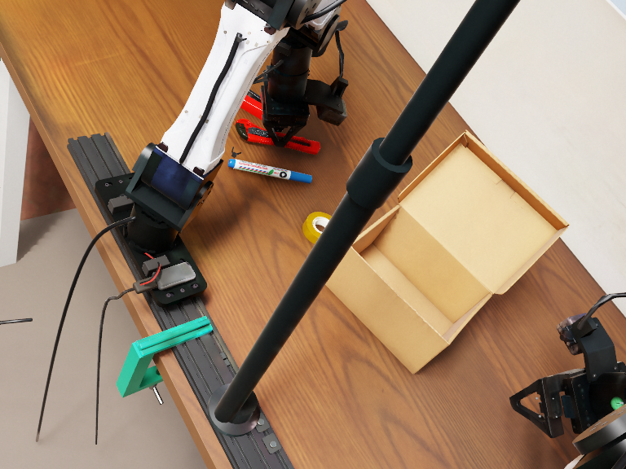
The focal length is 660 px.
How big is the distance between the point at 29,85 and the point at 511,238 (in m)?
0.749

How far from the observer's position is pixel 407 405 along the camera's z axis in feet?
3.014

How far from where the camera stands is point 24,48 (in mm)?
1028

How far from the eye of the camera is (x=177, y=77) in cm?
112.2

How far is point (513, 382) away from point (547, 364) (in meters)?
0.088

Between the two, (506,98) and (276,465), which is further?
(506,98)

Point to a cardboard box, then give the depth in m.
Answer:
[409,277], 1.052 m

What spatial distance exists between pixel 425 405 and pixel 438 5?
840 mm

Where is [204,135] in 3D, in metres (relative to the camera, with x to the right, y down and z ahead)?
(-0.121, -0.110, 0.735)

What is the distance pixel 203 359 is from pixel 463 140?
491 mm

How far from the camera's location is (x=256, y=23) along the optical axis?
0.657 meters

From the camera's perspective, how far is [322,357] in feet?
2.988

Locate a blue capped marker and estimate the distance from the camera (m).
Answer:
(286,176), 1.070 m

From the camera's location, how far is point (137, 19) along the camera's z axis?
1.169 metres

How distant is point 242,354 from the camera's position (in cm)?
86.6

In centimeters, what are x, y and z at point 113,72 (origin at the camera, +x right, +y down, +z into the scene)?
(-32.2, -26.2, 107.1)

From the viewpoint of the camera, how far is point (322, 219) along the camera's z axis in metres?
1.042

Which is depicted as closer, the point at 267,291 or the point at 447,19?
the point at 267,291

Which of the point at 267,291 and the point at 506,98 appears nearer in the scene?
the point at 267,291

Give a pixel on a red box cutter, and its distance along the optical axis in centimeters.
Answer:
(257,133), 108.3 centimeters
